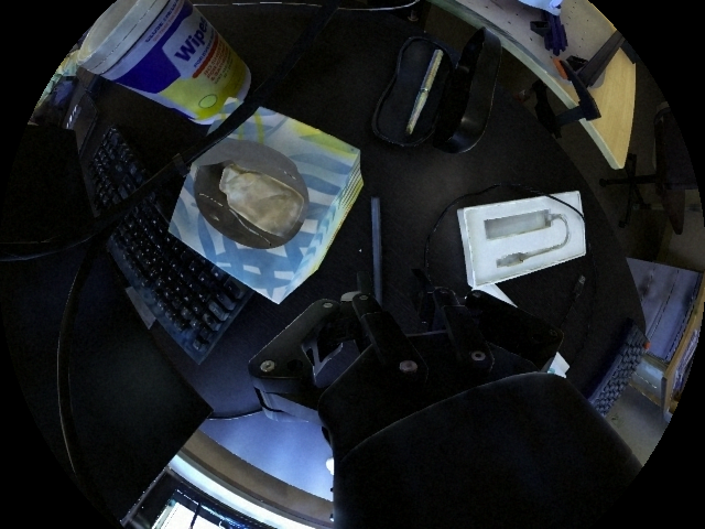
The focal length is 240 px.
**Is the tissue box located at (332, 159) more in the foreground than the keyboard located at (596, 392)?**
yes

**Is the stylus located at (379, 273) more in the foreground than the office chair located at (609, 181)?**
yes

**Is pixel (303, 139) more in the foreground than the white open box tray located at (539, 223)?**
yes

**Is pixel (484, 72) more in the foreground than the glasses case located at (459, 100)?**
yes

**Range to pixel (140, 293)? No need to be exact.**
approximately 27 cm

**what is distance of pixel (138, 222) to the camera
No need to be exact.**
approximately 25 cm

